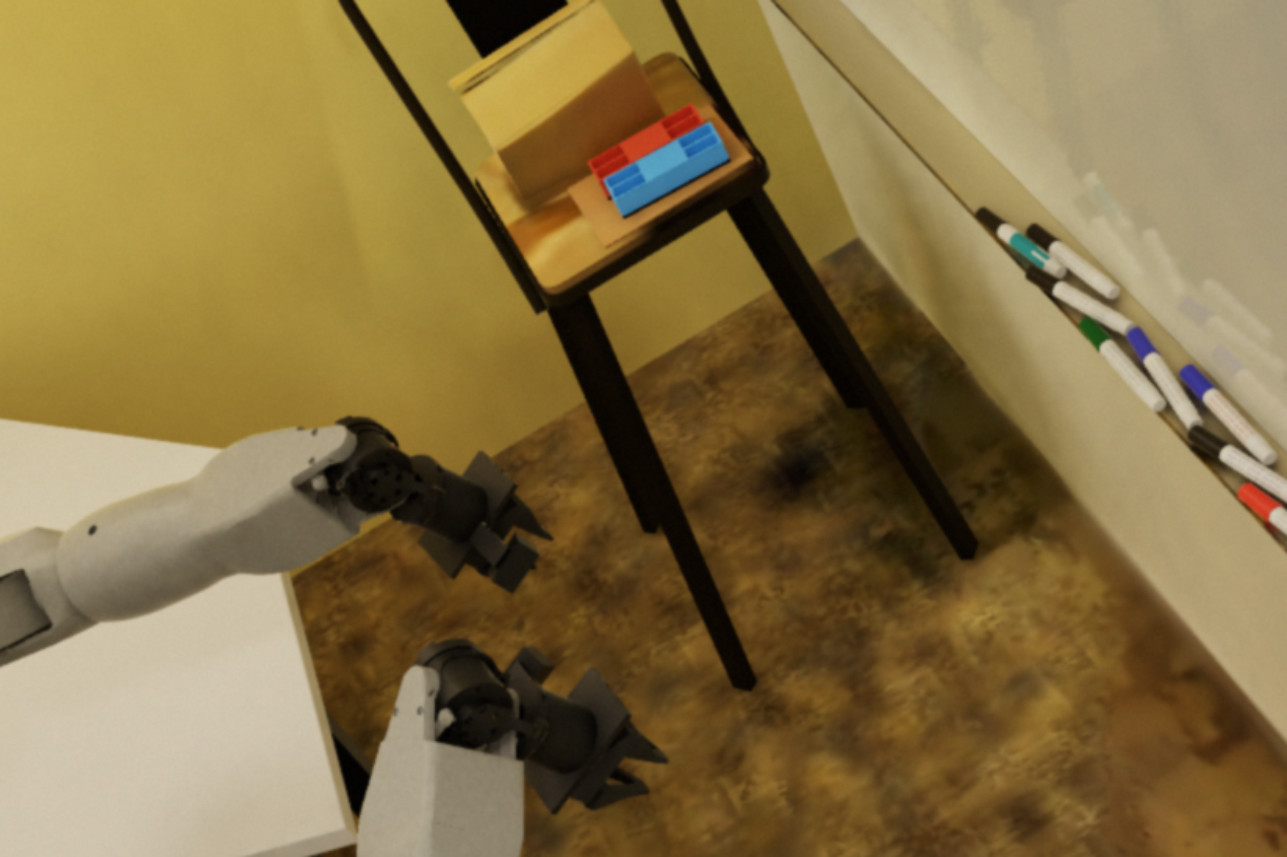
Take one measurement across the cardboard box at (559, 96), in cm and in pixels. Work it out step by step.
Actual size ≈ 20.5 cm
Endpoints: (489, 143), (633, 49)
Apparent size = √((633 − 489)² + (143 − 49)²) = 172 px
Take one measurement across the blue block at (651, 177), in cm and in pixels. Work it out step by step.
Actual size ≈ 14.4 cm
Endpoints: (613, 199), (721, 140)
Apparent size = √((721 − 613)² + (199 − 140)²) = 123 px
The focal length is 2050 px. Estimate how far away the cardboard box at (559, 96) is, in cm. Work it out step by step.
Distance from the camera = focal length × actual size ÷ apparent size = 2050 × 20.5 ÷ 172 = 244.3 cm
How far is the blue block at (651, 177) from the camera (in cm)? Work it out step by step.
Distance from the camera = focal length × actual size ÷ apparent size = 2050 × 14.4 ÷ 123 = 240.0 cm
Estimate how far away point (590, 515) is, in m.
3.263
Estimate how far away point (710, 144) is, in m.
2.424
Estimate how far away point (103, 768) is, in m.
2.213
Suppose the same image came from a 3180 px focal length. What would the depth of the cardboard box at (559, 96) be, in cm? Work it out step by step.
Distance from the camera = focal length × actual size ÷ apparent size = 3180 × 20.5 ÷ 172 = 379.0 cm
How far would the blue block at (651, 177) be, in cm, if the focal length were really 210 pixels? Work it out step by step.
Distance from the camera = focal length × actual size ÷ apparent size = 210 × 14.4 ÷ 123 = 24.6 cm
